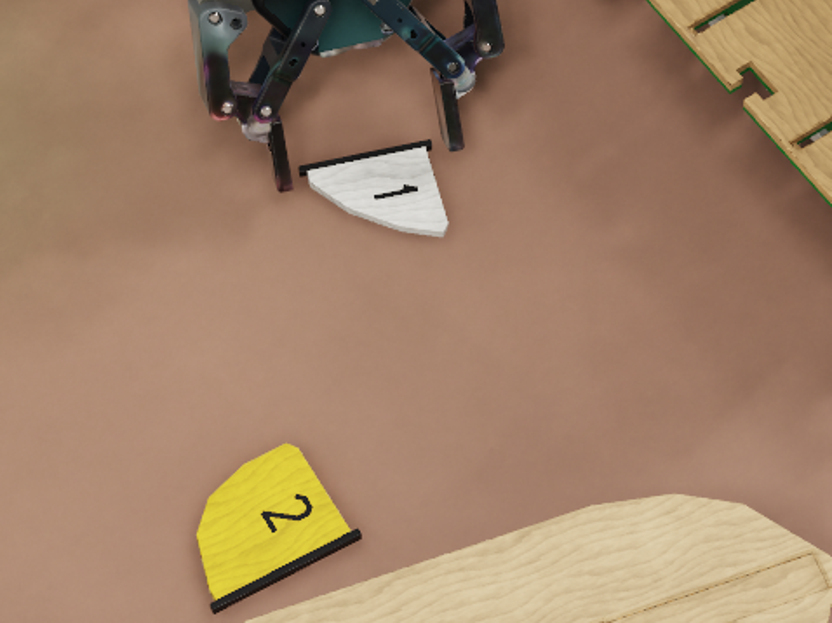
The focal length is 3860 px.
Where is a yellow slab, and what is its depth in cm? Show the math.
Pixel: (275, 533)
Opposite edges: (200, 554), (325, 490)
Apparent span = √((325 − 200)² + (554 − 490)²) = 140 px
Actual span ≈ 6.5 cm
Distance from the camera = focal length × actual span / apparent span = 3860 × 6.5 / 140 = 179.2 cm
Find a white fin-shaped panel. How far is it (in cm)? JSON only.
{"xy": [362, 181], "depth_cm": 187.6}
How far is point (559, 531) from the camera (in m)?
1.662
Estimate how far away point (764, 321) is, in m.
1.833
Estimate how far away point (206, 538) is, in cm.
176.9
